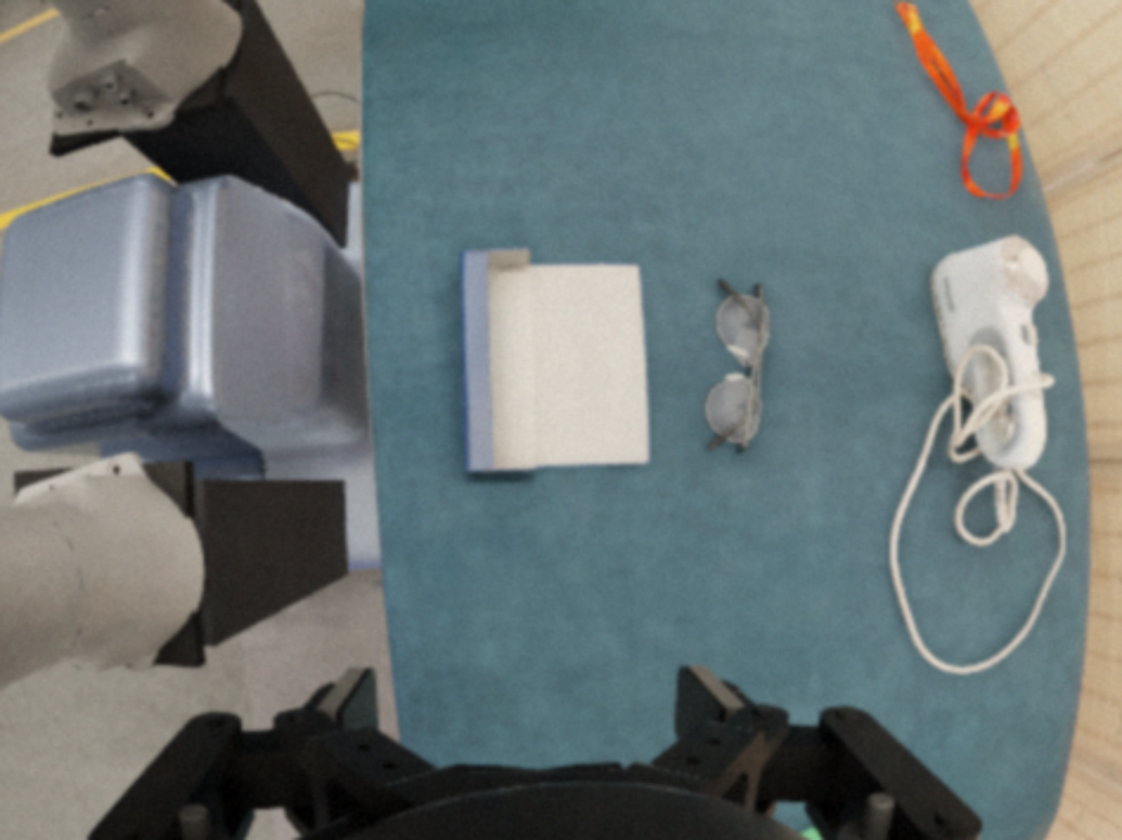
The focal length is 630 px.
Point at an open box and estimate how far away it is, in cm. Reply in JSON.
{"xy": [576, 405], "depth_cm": 46.3}
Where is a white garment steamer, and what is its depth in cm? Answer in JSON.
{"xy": [966, 285], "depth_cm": 40.5}
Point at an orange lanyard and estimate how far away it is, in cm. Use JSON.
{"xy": [910, 17], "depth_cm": 43.3}
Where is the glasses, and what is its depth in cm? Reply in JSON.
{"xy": [737, 325], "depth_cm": 45.9}
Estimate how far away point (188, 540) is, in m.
0.46
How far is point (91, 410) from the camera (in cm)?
48.2
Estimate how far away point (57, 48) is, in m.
0.37
